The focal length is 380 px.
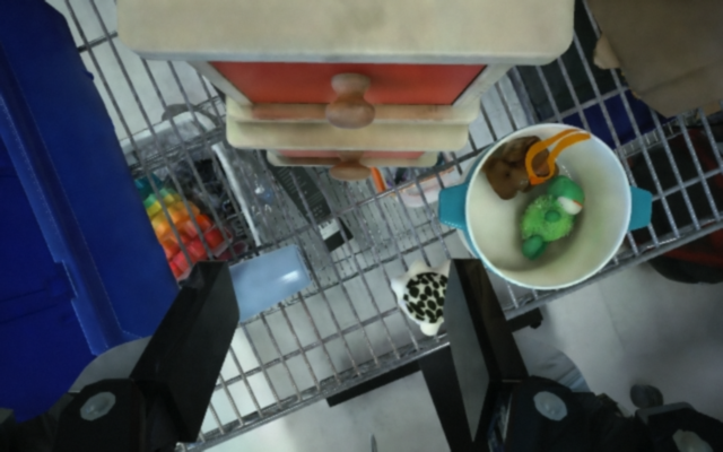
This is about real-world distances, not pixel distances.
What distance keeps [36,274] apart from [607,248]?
0.472 m

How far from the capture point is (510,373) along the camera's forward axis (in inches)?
2.77

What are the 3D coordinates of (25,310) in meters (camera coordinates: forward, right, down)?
(0.313, -0.273, 0.068)

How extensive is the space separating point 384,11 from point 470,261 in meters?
0.086

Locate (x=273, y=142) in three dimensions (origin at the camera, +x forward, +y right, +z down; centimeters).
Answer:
(23.7, -5.4, -5.1)

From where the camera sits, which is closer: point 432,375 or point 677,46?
point 677,46

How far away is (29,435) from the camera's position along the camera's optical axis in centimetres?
6.4

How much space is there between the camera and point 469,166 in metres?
0.326

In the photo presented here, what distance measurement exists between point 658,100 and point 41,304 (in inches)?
21.92

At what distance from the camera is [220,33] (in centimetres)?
12.6

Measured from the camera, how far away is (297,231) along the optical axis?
35.5 cm

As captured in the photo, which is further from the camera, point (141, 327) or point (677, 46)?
point (677, 46)

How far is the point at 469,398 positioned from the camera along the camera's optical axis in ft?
0.275

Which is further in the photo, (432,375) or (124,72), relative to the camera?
(432,375)

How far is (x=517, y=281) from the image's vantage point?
293 mm

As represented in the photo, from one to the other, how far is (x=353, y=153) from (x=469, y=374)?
0.721 ft

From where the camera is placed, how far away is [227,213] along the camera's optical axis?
801mm
